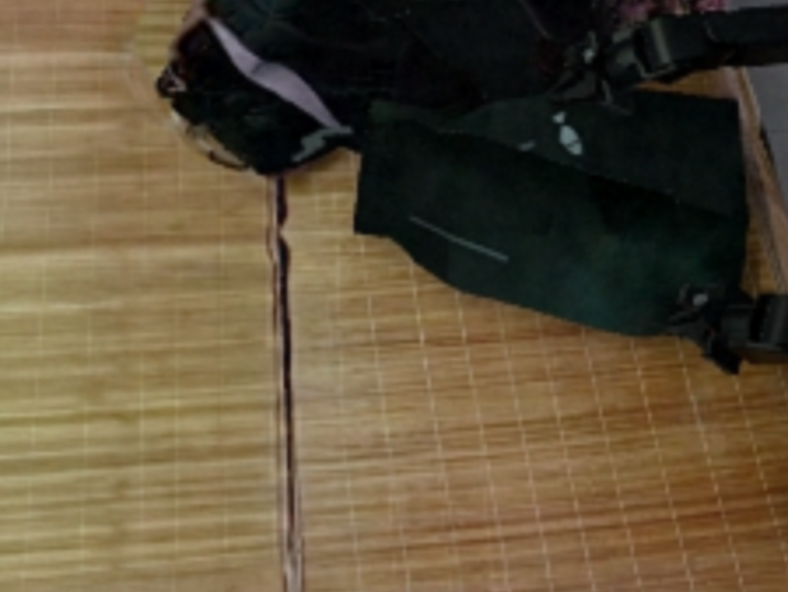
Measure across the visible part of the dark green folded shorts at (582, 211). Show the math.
Physical span ≈ 52.0 cm
Edges: (354, 211), (748, 211)
Apparent span = 748 - 354 = 394 px
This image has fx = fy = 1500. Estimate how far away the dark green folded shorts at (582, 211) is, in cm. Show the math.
Depth = focal length × physical span / apparent span = 1500 × 52.0 / 394 = 198.0 cm
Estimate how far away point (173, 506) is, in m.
1.754
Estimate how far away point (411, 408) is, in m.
1.858
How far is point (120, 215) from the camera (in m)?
1.966
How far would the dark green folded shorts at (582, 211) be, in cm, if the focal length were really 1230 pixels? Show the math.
Depth = focal length × physical span / apparent span = 1230 × 52.0 / 394 = 162.3 cm
